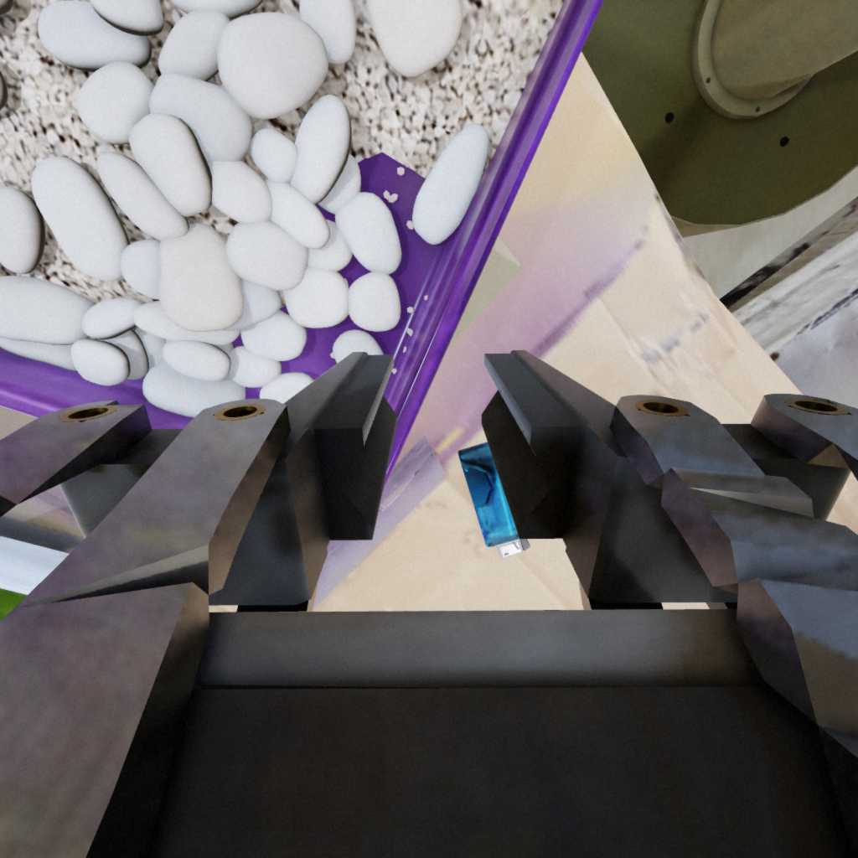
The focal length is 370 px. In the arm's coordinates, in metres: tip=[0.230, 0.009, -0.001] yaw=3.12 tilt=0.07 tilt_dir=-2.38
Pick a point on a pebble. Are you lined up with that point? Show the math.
Pebble: pixel (194, 288)
Spot straight below the gripper: (431, 362)
Gap right in the picture ≈ -0.098 m
Gap up in the picture ≈ 0.030 m
Picture right, in the arm's axes = (cos(yaw), sin(yaw)) = (cos(3.12), sin(3.12)) = (-1.000, 0.022)
Picture up, in the arm's axes = (-sin(yaw), cos(yaw)) = (-0.022, -1.000)
Move = gap right · picture right + gap up · picture up = -0.098 · (-1.000, 0.022) + 0.030 · (-0.022, -1.000) = (0.097, -0.032) m
Goal = tip + move = (0.230, 0.009) + (0.097, -0.032) = (0.327, -0.023) m
Length of the move = √(0.097² + (-0.032)²) = 0.102 m
Lined up (within 0.02 m)? 0.102 ≥ 0.02, so no
